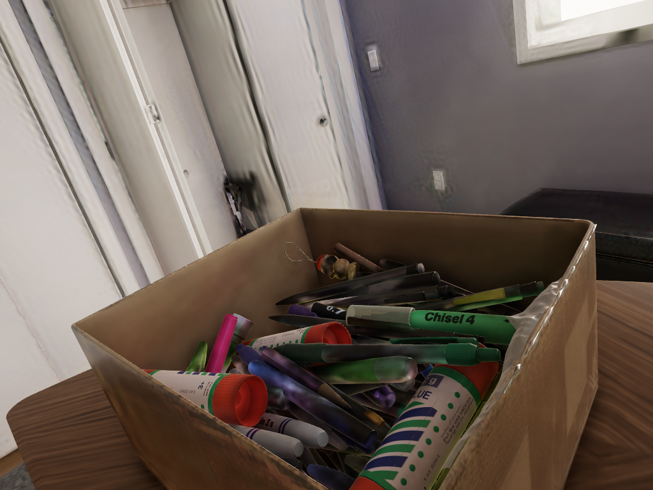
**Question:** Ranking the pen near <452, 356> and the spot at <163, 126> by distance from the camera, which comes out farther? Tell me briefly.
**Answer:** Farther: the spot at <163, 126>

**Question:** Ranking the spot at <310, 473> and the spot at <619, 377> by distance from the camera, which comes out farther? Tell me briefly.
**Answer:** Farther: the spot at <619, 377>

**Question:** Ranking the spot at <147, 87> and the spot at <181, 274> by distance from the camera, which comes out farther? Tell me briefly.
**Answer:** Farther: the spot at <147, 87>

